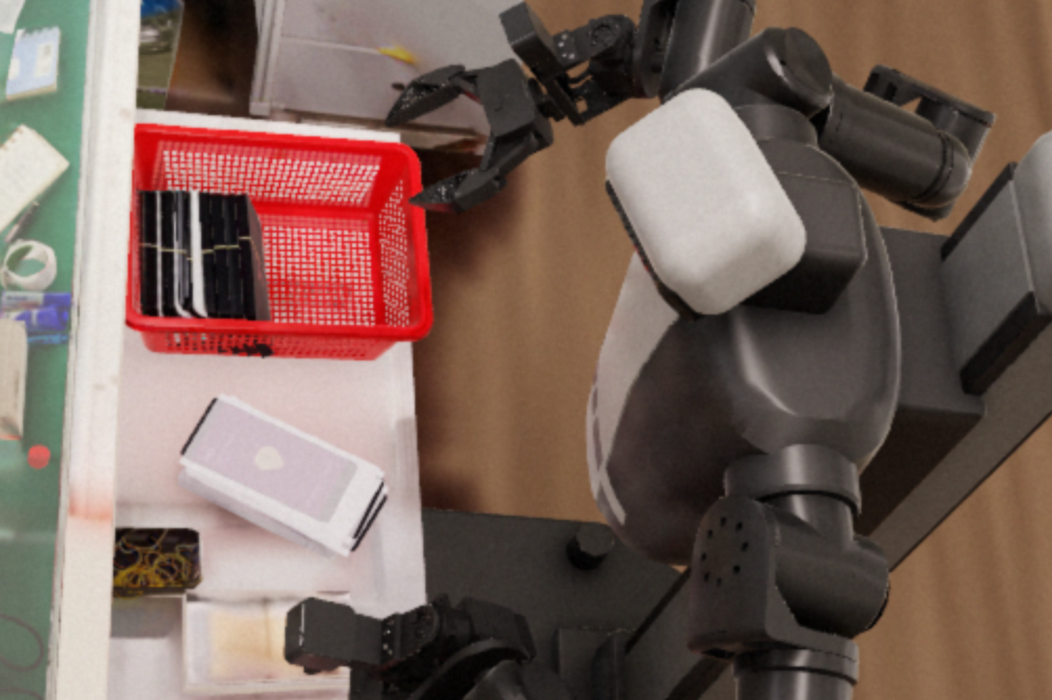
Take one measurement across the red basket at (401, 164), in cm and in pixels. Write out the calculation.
Physical span ≈ 24.2 cm
Opposite edges: (276, 357), (288, 134)
Span in the image = sqrt((288 - 276)^2 + (357 - 134)^2) = 223 px
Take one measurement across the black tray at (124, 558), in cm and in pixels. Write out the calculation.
Physical span ≈ 6.6 cm
Opposite edges: (157, 528), (157, 596)
Span in the image = 596 - 528 = 68 px
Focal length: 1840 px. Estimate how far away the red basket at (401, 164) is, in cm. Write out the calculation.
Depth = focal length * physical span / span in the image = 1840 * 24.2 / 223 = 199.7 cm
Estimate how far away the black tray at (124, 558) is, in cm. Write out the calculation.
Depth = focal length * physical span / span in the image = 1840 * 6.6 / 68 = 178.6 cm
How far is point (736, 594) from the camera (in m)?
1.31
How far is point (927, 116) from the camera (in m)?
1.82
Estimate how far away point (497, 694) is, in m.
1.35
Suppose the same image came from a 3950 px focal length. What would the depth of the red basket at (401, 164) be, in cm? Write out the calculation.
Depth = focal length * physical span / span in the image = 3950 * 24.2 / 223 = 428.7 cm
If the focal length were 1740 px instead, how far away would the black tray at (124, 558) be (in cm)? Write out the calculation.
Depth = focal length * physical span / span in the image = 1740 * 6.6 / 68 = 168.9 cm
